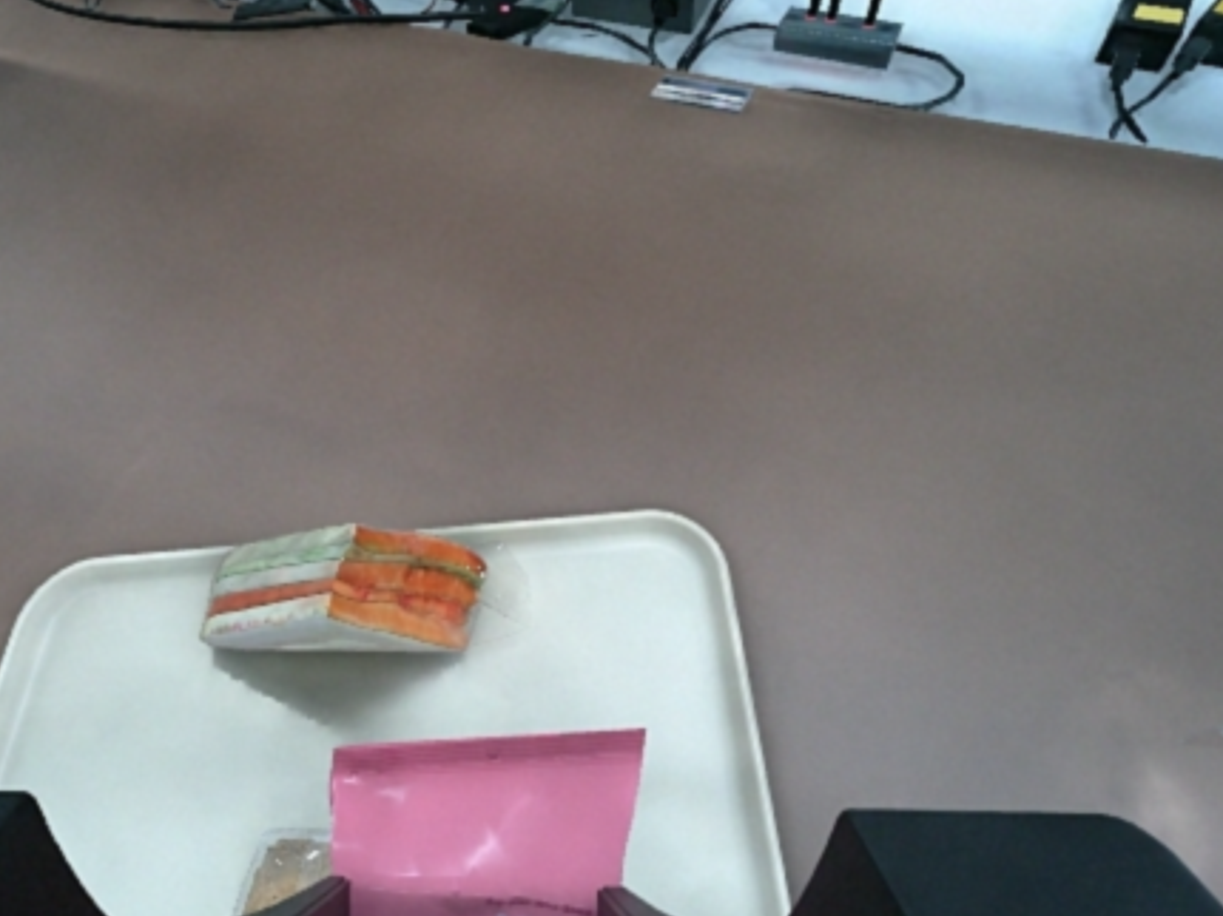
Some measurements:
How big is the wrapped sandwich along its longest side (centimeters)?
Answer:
15.9
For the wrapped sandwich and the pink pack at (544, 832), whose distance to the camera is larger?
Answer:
wrapped sandwich
